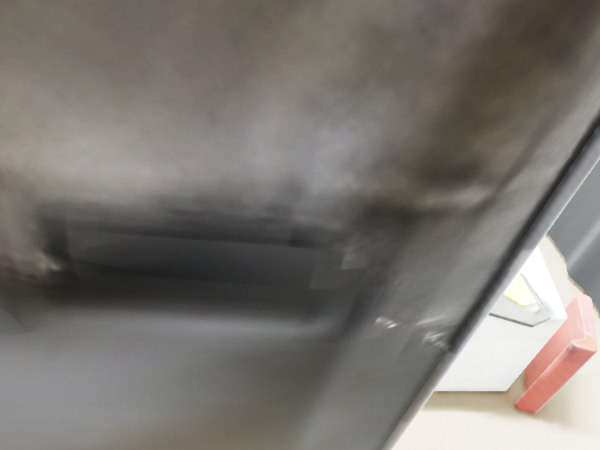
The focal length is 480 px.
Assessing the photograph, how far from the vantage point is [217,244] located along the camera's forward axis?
0.252 metres

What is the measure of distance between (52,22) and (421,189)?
0.589ft

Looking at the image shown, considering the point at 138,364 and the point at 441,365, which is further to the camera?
the point at 441,365

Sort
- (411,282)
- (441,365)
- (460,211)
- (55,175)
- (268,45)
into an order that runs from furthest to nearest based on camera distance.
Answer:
1. (441,365)
2. (411,282)
3. (460,211)
4. (55,175)
5. (268,45)

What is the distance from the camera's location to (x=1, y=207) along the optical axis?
23.4 cm

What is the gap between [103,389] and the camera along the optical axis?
361mm

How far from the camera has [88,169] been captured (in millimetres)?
222

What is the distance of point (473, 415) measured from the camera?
122.1cm

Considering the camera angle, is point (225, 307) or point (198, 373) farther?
point (198, 373)

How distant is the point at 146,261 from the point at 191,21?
0.126 meters

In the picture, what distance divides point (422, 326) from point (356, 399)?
10.6 cm

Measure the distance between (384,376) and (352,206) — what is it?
21.7 cm

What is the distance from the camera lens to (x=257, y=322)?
30.3 centimetres

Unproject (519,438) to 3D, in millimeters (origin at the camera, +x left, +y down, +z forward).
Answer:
(-547, 532, 1194)

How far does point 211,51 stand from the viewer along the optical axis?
7.83 inches

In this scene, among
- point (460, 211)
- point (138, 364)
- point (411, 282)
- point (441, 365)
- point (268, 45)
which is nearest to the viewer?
point (268, 45)

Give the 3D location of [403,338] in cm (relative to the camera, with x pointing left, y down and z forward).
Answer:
(-7.9, 8.6, 36.5)

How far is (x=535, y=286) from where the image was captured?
1152 mm

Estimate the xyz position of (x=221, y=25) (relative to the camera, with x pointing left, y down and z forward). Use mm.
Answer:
(32, -80, 193)

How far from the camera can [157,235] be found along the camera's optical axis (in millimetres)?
245

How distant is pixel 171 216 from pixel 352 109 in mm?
102

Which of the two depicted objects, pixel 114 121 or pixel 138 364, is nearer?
pixel 114 121

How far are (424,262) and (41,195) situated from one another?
0.689 ft
